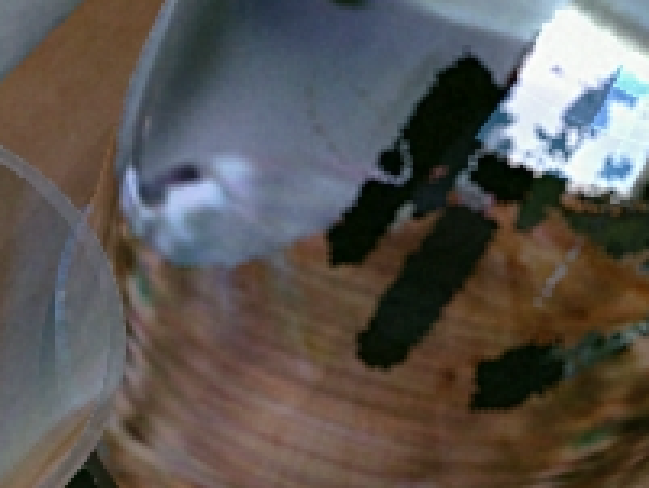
Query: Is the surface at x=214, y=340 farther from the camera than the silver kettle at x=431, y=172? (yes/no)
Result: yes
Query: I want to know how far the surface at x=182, y=253 is from the camera.
Result: 235 millimetres.
Query: Range to the surface at x=618, y=85?
Result: Depth: 182 millimetres.
